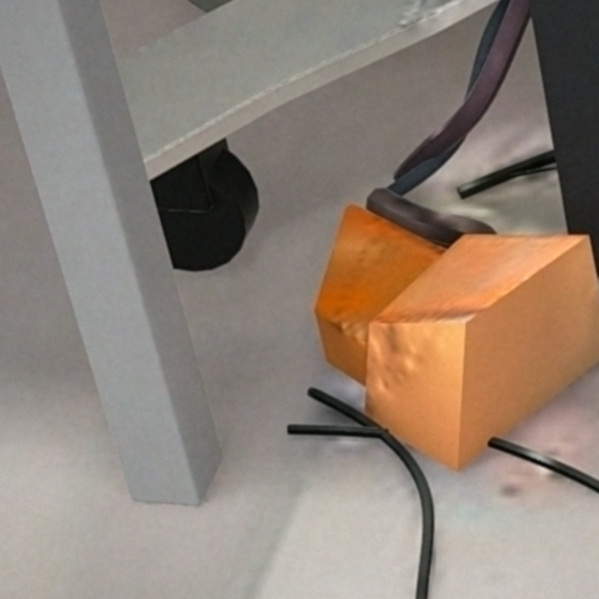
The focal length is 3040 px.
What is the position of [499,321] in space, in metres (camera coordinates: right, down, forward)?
(0.100, 0.011, 1.526)

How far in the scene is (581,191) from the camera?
162.8cm

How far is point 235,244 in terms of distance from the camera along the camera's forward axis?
5.613ft

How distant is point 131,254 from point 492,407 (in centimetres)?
21.0

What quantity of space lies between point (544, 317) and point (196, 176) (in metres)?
0.235

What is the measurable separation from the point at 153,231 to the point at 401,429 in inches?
7.17

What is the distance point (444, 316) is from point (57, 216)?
203mm

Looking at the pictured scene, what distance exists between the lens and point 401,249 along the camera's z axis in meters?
1.649

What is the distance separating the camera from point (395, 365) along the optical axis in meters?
1.569

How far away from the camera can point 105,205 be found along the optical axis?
146.0 centimetres

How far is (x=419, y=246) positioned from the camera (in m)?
1.649

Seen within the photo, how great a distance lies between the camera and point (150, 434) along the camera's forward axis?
1.556m

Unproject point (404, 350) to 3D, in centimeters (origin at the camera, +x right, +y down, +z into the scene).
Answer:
(5.4, 2.6, 155.8)

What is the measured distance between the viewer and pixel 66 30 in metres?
1.397

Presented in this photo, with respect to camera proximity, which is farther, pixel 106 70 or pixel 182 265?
pixel 182 265

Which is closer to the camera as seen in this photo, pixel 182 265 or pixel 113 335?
pixel 113 335

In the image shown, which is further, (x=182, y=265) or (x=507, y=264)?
(x=182, y=265)

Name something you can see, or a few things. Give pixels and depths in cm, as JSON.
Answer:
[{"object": "orange angular block", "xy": [474, 357], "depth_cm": 152.6}]
